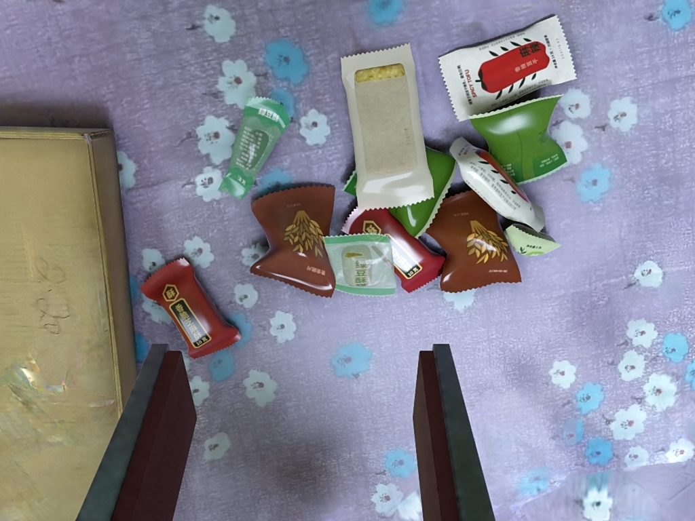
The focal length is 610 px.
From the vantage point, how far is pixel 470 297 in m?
0.402

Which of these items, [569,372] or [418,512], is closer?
[569,372]

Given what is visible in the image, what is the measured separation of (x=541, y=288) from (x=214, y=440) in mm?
248

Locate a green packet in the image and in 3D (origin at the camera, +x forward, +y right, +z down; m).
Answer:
(525,131), at (0.351, 0.103, -0.074)

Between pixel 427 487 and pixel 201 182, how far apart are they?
0.972 feet

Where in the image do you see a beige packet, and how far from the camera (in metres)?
(370,109), 0.350 metres

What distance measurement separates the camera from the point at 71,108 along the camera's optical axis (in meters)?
0.366

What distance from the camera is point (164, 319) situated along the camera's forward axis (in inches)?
15.80

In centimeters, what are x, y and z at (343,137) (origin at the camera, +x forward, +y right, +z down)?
(37.5, -0.2, -7.6)

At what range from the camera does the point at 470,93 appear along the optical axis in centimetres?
36.0

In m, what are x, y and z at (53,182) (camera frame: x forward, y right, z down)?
(0.375, -0.181, -0.048)

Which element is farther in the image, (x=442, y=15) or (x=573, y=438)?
(x=573, y=438)

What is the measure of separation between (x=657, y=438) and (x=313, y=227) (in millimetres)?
283

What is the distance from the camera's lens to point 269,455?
43.3 centimetres

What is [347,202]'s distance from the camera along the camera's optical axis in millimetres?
386

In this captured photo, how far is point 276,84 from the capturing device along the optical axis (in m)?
0.366

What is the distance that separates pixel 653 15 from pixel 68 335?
0.415 meters

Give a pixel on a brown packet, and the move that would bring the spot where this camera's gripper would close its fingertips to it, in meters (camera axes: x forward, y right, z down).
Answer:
[311, 209], offset (0.237, -0.012, -0.059)

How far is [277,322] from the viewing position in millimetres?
408

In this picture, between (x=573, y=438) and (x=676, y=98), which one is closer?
(x=676, y=98)
